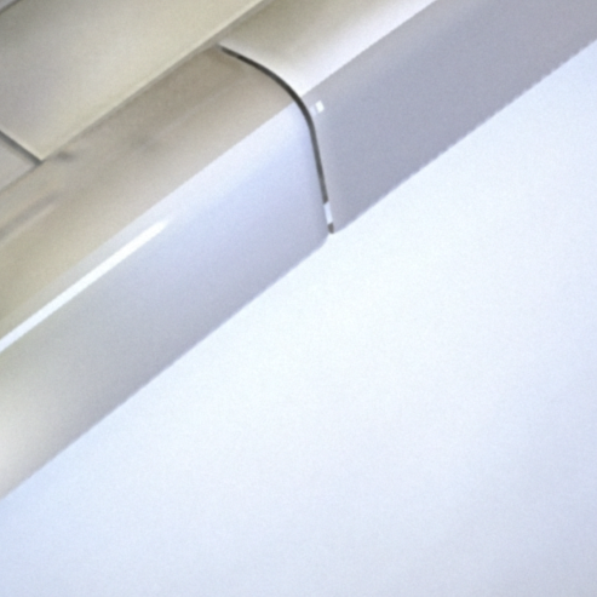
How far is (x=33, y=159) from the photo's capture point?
569 mm

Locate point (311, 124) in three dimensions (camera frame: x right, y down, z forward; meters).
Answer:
(0.004, -0.054, 0.600)

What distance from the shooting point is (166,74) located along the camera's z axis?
58.6 centimetres

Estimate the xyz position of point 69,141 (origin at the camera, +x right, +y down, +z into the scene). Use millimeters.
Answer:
(-67, -46, 572)

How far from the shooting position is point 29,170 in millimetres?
566

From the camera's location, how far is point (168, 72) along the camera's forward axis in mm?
586

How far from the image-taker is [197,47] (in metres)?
0.592

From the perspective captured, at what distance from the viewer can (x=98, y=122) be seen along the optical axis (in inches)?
22.67

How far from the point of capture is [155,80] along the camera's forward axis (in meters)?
0.585

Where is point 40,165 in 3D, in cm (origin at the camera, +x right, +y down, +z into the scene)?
(-7.5, -3.9, 56.7)

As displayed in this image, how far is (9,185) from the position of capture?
0.563 meters

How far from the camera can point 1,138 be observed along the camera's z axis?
57.7cm
